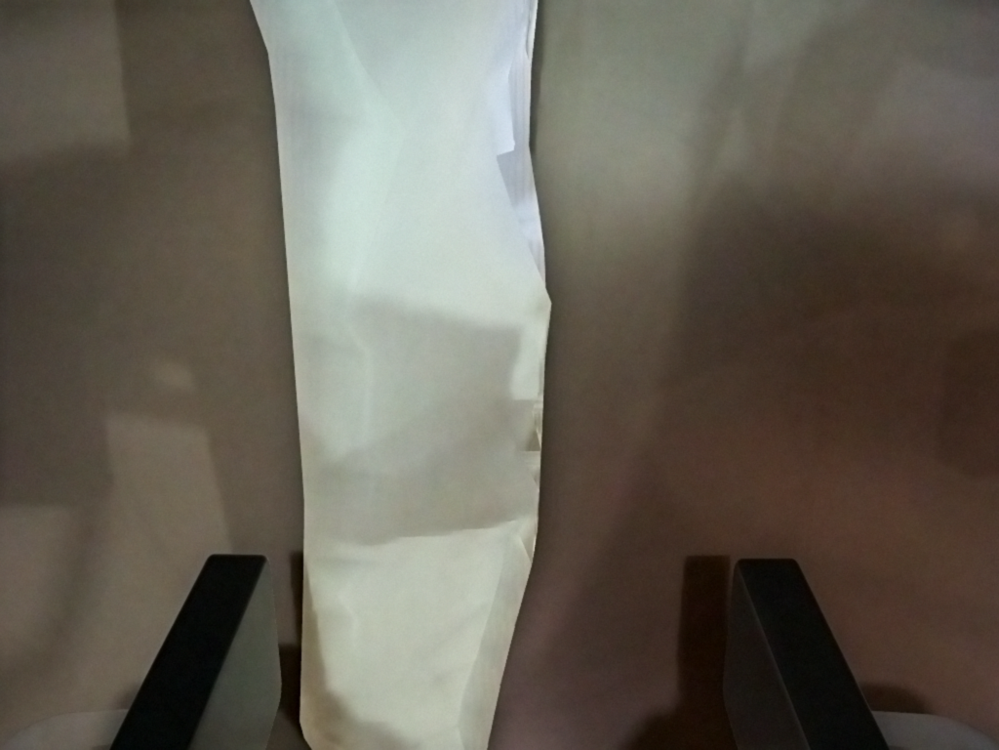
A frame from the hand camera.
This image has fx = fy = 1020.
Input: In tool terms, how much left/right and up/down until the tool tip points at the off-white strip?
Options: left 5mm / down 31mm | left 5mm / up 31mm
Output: left 5mm / up 31mm
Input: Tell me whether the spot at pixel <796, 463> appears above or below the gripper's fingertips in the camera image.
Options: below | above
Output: above
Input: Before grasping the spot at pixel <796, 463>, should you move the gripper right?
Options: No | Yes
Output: Yes
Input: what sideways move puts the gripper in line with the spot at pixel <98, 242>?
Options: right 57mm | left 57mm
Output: left 57mm
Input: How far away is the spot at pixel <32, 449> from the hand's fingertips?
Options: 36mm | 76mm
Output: 76mm
